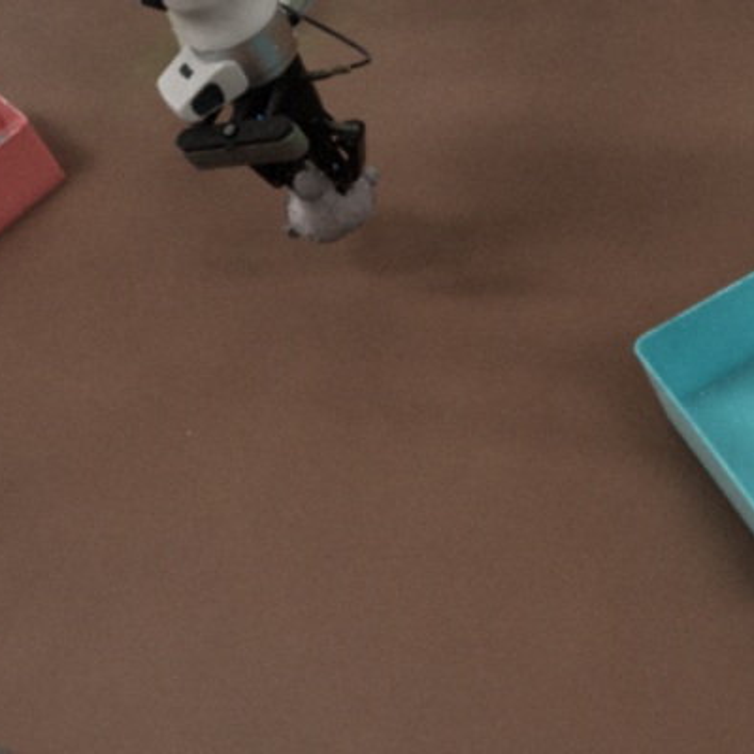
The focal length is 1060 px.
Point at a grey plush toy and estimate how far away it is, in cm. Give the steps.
Location: (311, 195)
Edge pixels: (284, 200), (372, 206)
Span in the image = √((372 − 284)² + (206 − 200)²) = 88 px
Physical span ≈ 9.2 cm
Distance from the camera = focal length × physical span / span in the image = 1060 × 9.2 / 88 = 110.8 cm
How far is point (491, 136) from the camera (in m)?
1.230
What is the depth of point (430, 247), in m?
1.156
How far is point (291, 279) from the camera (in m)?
1.202
